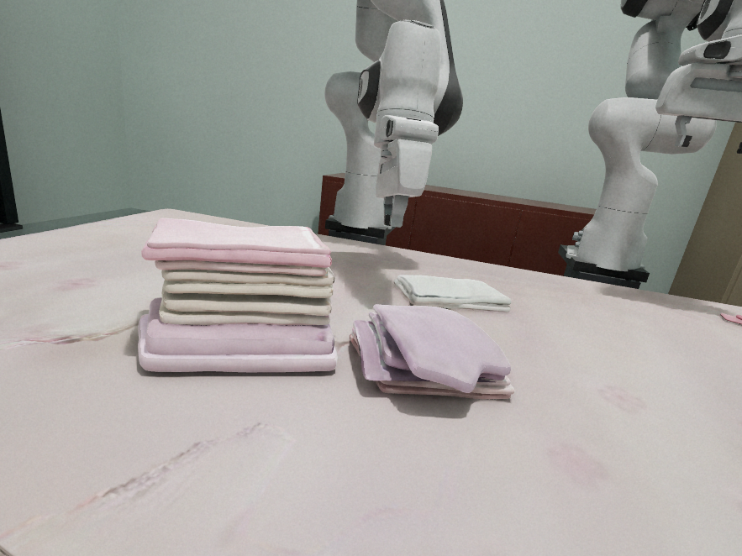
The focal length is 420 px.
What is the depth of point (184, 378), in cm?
42.5
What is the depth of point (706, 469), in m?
0.38
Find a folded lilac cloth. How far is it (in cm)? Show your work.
Position in the image: (389, 338)
Edges: (356, 337), (506, 357)
Size in pixels = √((506 - 356)² + (357 - 337)²) = 151 px
Real size ≈ 16.4 cm
Depth = focal length × real size / size in pixels = 420 × 16.4 / 151 = 45.6 cm
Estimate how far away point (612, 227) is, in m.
1.01
